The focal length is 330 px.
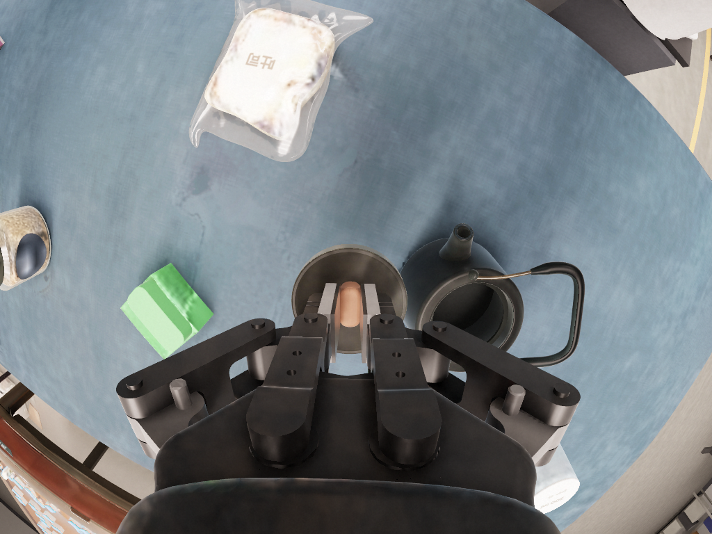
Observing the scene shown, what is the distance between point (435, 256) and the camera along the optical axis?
231 millimetres

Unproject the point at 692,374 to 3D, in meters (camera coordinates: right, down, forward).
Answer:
(0.559, 0.179, 0.321)

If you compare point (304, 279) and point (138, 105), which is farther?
point (138, 105)

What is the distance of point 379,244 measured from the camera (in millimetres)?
262

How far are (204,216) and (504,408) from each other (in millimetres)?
257

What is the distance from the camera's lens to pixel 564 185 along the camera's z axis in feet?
0.802

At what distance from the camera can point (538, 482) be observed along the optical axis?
0.232m

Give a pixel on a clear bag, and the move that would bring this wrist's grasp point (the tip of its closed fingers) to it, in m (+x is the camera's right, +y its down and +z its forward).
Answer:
(276, 69), offset (-0.053, -0.158, 0.045)

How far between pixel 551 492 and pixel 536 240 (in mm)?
243

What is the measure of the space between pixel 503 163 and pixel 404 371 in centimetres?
22.4

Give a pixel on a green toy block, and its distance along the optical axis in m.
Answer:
(156, 305), 0.223 m

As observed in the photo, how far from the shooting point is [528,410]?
0.247 feet

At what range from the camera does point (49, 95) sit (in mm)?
211

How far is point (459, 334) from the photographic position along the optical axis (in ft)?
0.347

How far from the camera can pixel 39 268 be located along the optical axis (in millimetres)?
248

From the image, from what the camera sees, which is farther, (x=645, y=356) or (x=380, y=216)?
(x=645, y=356)

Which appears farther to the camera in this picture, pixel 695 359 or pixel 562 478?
pixel 695 359

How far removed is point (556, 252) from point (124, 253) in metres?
0.407

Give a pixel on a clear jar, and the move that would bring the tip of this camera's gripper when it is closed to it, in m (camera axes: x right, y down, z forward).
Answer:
(15,236), offset (-0.341, -0.051, 0.050)

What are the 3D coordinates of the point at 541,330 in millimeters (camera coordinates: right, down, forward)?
(183, 63, 286)
